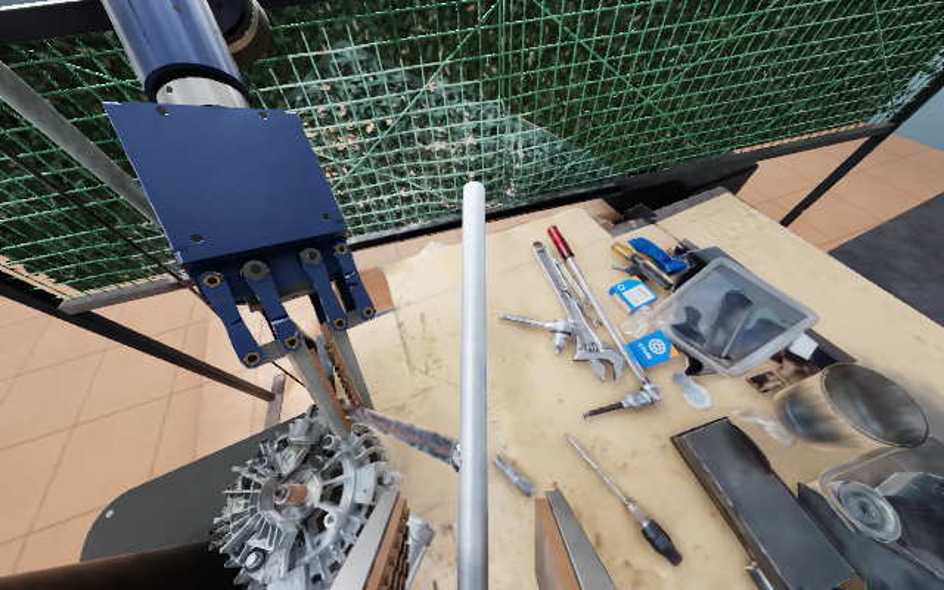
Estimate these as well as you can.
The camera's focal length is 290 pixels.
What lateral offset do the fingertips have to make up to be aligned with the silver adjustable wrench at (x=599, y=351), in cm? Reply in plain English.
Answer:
Measured left/right from the fingertips, the silver adjustable wrench at (x=599, y=351) sits 17.7 cm to the right.
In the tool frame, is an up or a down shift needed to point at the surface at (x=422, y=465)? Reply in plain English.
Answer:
In the end effector's frame, the vertical direction toward the surface at (x=422, y=465) is down.
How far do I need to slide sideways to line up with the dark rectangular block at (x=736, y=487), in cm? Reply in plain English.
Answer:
The TCP must translate sideways to align with the dark rectangular block, by 25.3 cm to the right.
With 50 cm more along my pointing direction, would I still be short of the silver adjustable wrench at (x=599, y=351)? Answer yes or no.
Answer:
no
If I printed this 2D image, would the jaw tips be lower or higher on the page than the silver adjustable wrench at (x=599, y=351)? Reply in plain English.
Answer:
The jaw tips are lower in the 2D image.
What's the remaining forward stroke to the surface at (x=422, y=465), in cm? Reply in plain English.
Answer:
Moving straight along its axis, the tool tip reaches the level of the surface at (x=422, y=465) after 26.4 cm.
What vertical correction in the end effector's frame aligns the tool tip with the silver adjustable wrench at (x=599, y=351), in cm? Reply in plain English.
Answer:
For the arm to point straight at the silver adjustable wrench at (x=599, y=351), its up/down shift in the gripper frame is 1.8 cm down.
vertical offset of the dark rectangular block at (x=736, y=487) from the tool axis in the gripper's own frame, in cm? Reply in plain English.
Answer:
The up/down offset of the dark rectangular block at (x=736, y=487) from the tool axis, in the end effector's frame, is 12.2 cm down.
